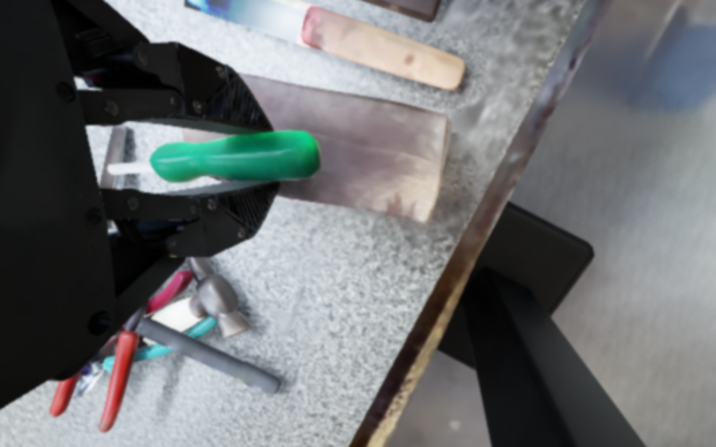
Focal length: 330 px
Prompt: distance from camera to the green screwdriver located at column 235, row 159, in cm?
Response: Around 17.4cm

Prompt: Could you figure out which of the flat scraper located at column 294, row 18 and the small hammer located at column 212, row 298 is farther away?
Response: The small hammer

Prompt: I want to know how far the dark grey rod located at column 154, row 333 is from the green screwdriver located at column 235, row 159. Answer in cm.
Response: Around 22.4cm

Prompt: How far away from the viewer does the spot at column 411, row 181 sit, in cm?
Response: Around 19.6cm

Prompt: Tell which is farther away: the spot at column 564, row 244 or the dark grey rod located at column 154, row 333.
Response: The spot at column 564, row 244

